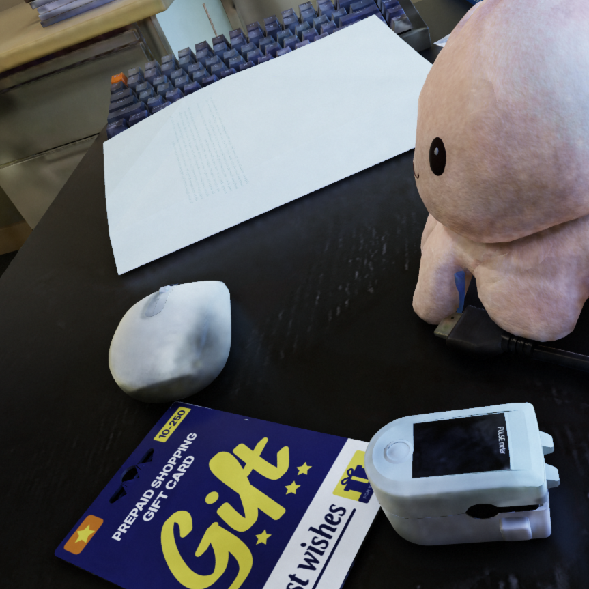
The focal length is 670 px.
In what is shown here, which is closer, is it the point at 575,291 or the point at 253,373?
the point at 575,291

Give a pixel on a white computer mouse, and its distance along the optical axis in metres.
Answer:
(185, 330), 0.341 metres

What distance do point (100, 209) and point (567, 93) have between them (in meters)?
0.45

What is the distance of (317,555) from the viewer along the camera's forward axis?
24.0 centimetres

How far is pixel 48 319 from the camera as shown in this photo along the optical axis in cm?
46.9

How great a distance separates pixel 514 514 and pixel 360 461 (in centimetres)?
7.3

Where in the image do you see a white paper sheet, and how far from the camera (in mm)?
(190, 170), 536 mm

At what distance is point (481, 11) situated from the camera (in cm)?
26.0

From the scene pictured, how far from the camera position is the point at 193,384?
0.34m

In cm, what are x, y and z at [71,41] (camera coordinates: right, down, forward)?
(-43.5, -49.1, 136.2)

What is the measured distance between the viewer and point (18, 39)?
146.7 centimetres

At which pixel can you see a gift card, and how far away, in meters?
(211,504), 0.278 meters

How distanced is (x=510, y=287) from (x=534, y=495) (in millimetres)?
95

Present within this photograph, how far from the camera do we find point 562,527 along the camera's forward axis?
0.22 meters

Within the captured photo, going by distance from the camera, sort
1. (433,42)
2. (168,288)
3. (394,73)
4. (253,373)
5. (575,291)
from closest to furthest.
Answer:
1. (575,291)
2. (253,373)
3. (168,288)
4. (394,73)
5. (433,42)

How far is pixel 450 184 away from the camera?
10.20 inches

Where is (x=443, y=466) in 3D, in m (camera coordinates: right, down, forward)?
(0.049, 0.057, 0.214)

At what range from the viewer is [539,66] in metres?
0.23

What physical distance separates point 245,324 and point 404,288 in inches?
3.64

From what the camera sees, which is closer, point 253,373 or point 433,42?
point 253,373

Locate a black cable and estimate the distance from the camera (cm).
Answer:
(463, 327), 29.8 cm
